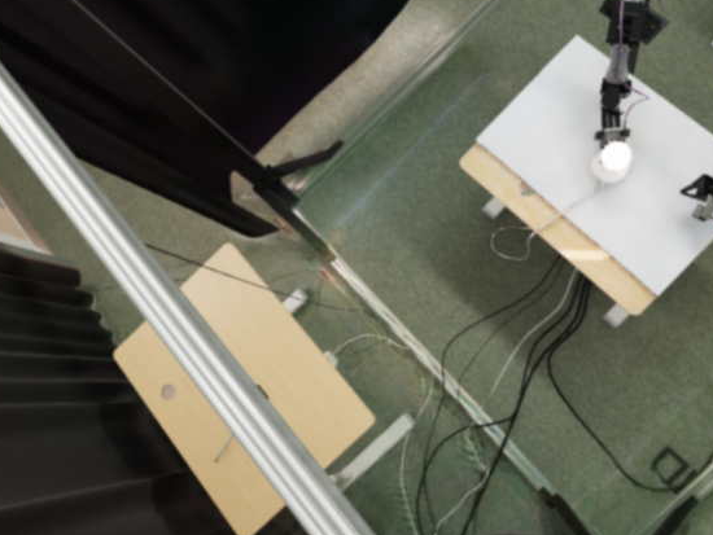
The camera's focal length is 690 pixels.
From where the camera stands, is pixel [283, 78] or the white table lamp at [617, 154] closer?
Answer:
The white table lamp at [617, 154].
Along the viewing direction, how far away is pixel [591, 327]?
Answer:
2.78m.
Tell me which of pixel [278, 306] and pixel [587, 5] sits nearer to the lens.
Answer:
Pixel [278, 306].
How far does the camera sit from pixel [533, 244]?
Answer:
2.90m.
